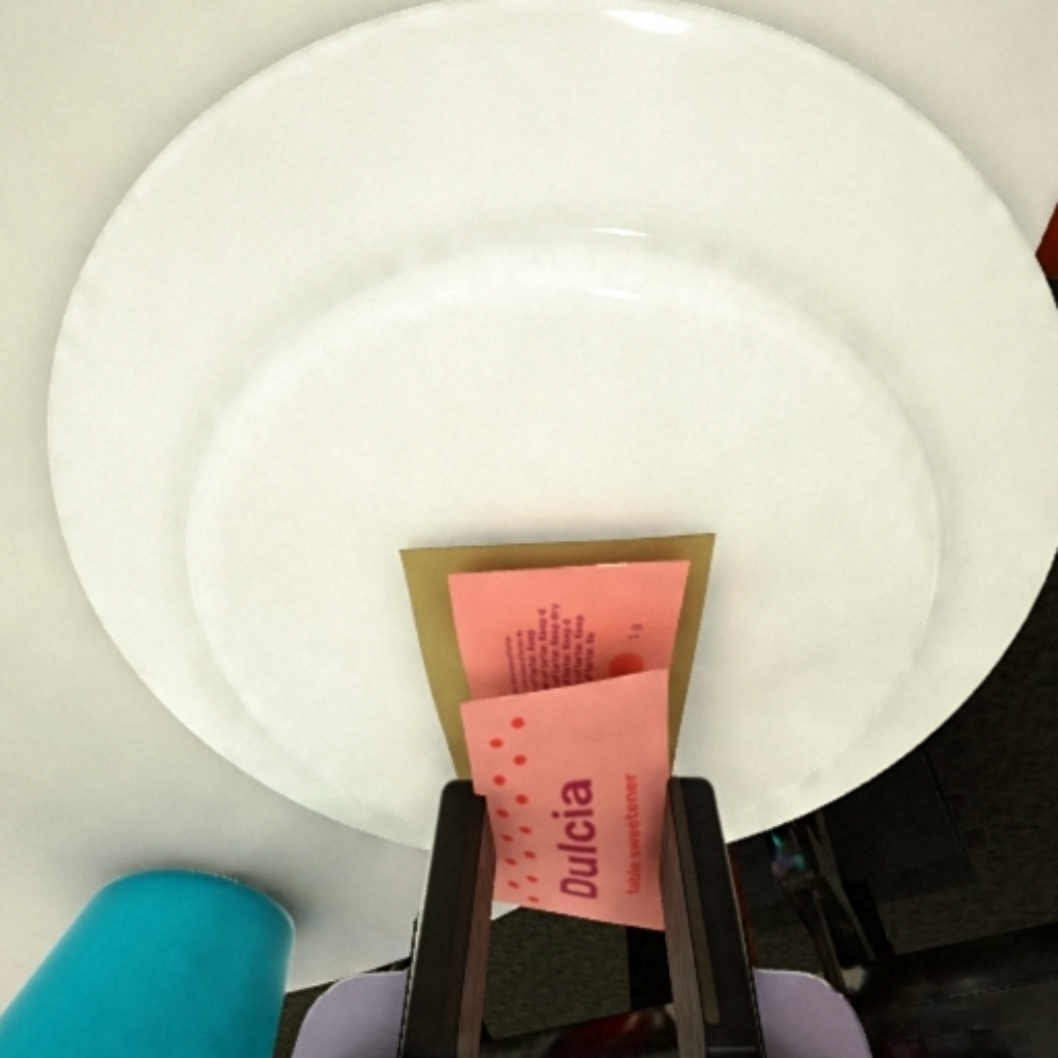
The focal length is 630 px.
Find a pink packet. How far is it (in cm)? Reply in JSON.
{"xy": [542, 757], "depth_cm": 9.1}
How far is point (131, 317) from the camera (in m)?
0.09
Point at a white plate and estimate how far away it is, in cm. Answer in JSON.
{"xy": [284, 370], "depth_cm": 8.8}
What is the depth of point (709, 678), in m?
0.12
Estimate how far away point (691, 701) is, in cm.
12.5
